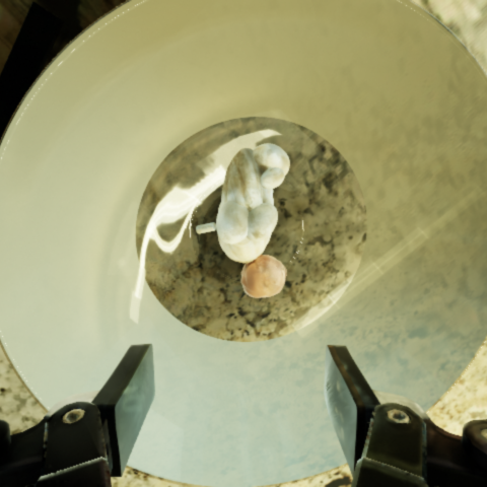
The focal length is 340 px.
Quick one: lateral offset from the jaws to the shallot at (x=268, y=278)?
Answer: 2.0 cm right.
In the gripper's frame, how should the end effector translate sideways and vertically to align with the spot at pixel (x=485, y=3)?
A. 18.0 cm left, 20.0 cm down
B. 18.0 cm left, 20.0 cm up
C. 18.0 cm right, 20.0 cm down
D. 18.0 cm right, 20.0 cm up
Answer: D
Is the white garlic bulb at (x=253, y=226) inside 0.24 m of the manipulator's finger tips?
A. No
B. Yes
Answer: B
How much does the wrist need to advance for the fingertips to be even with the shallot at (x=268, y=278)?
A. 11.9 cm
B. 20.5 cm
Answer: A
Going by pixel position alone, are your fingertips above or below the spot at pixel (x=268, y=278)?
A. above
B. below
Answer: B
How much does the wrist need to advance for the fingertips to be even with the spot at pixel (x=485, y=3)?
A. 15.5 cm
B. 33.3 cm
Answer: A
